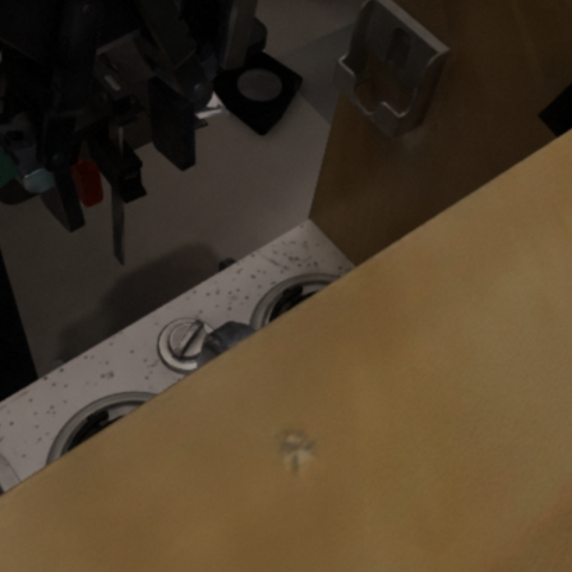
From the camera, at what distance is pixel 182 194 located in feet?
4.994

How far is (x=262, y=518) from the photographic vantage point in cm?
24.4

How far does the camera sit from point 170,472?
0.248 m

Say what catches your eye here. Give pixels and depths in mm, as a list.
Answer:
- stove knob [191, 336]: 723 mm

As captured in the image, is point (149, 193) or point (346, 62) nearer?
point (346, 62)

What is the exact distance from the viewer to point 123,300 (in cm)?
139.4

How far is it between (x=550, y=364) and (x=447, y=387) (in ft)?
0.123

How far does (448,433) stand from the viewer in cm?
26.6

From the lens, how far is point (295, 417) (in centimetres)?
26.2

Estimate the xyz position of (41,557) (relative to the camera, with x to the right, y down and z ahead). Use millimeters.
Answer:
(-67, 74, 231)

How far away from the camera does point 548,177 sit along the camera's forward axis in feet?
1.075

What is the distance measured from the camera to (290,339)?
276 millimetres

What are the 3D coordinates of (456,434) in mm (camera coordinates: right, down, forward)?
(53, 46, 266)

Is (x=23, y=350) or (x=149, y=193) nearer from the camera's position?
(x=23, y=350)

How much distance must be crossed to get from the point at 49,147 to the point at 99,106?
42.3 centimetres

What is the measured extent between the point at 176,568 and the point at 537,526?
0.106 metres

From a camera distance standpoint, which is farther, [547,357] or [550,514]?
[547,357]

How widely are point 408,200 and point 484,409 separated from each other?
0.429 metres
